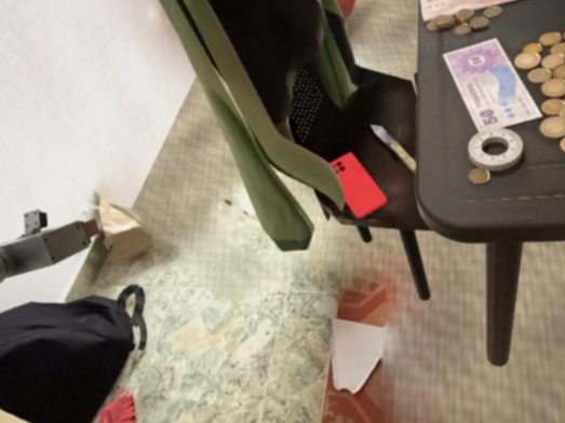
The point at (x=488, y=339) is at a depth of 34 in.
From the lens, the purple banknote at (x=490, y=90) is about 19 in away.
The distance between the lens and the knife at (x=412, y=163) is 34 in.
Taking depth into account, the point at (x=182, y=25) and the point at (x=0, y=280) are 16 in apart.
